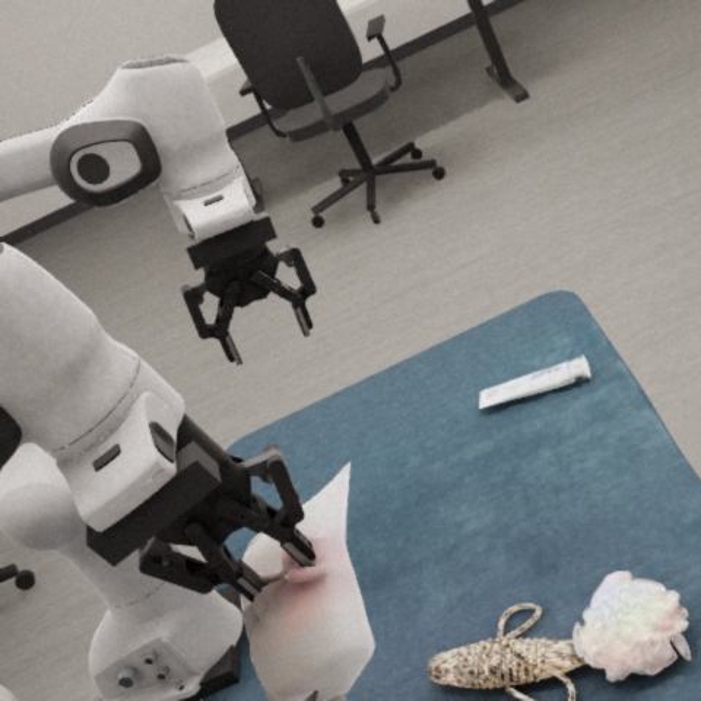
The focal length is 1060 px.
- the pearly white ruffled ball at column 638, row 644 width: 0.4 ft
- the white tube at column 535, row 383 depth estimate: 5.3 ft
